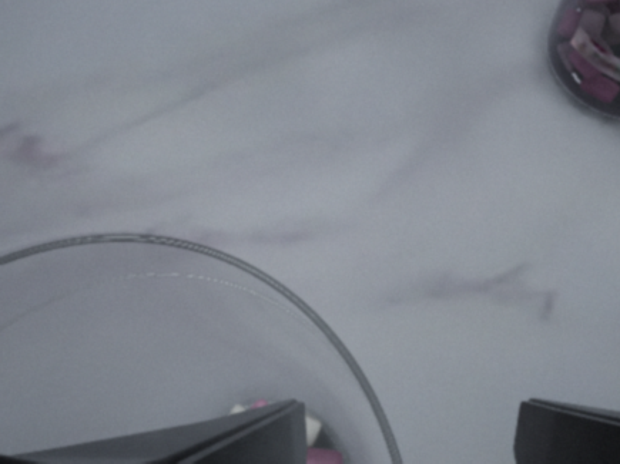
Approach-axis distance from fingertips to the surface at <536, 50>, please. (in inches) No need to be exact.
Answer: 9 in.
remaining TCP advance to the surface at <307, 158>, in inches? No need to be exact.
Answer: 7 in.
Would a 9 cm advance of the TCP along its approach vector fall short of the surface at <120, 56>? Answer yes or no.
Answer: Yes.
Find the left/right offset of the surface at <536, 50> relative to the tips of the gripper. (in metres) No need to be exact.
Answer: Right: 0.08 m.
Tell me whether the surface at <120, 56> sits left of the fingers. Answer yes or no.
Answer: Yes.
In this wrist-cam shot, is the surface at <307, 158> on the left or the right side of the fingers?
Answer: Left.
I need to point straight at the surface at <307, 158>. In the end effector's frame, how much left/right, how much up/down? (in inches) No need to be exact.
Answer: Left: 1 in, down: 1 in.
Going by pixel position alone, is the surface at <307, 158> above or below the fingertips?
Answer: Above.
